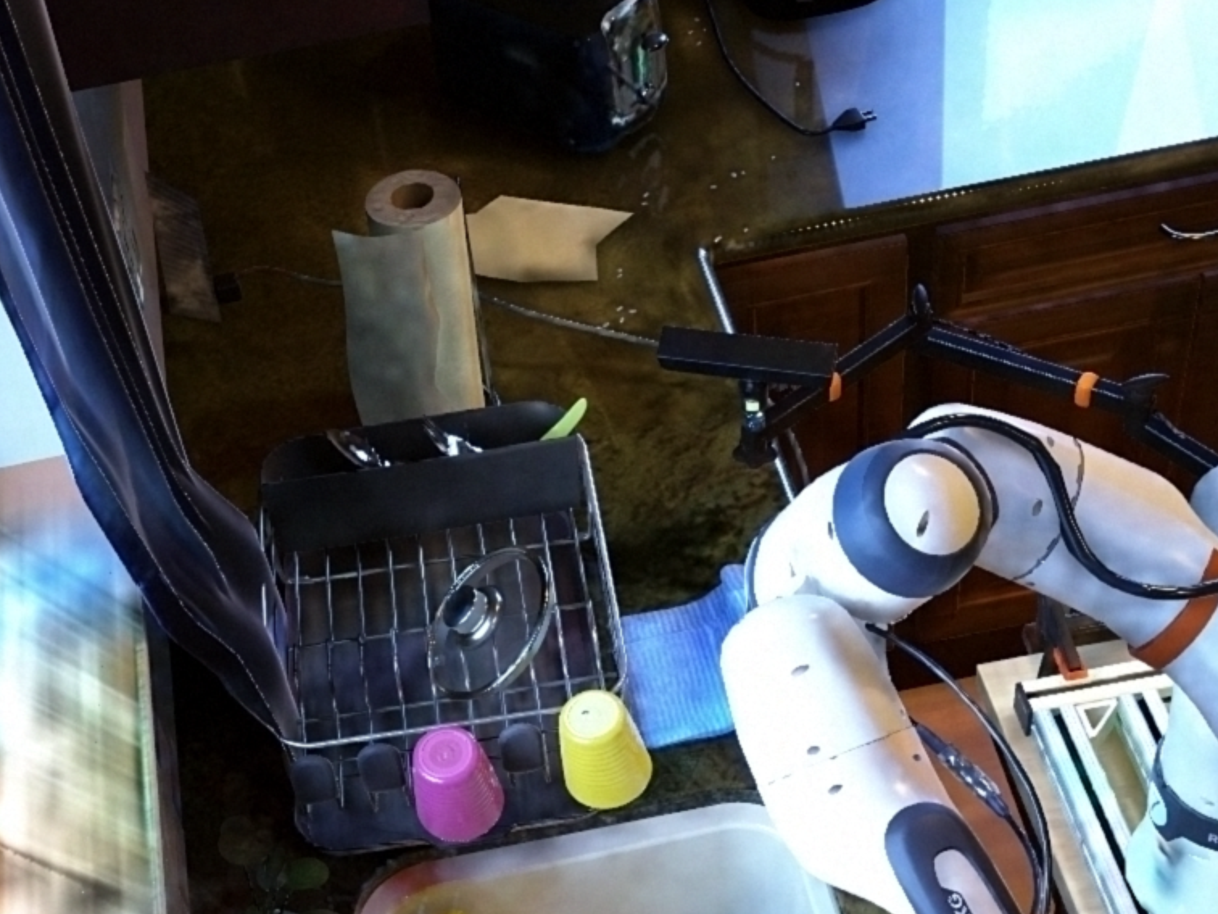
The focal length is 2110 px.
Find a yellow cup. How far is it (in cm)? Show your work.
Pixel: (592, 777)
Edge pixels: (575, 694), (622, 804)
Span in the image = √((622 - 575)² + (804 - 694)²) = 120 px
Actual span ≈ 10.4 cm
Distance from the camera = focal length · actual span / span in the image = 2110 · 10.4 / 120 = 182.9 cm
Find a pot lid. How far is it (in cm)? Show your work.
Pixel: (487, 637)
Edge pixels: (452, 699), (528, 548)
Span in the image = √((528 - 452)² + (699 - 548)²) = 169 px
Actual span ≈ 15.3 cm
Distance from the camera = focal length · actual span / span in the image = 2110 · 15.3 / 169 = 191.0 cm
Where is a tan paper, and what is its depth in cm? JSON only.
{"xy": [529, 228], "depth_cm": 243.1}
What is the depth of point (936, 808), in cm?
132.3
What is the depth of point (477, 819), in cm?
178.3
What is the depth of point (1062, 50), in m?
2.555
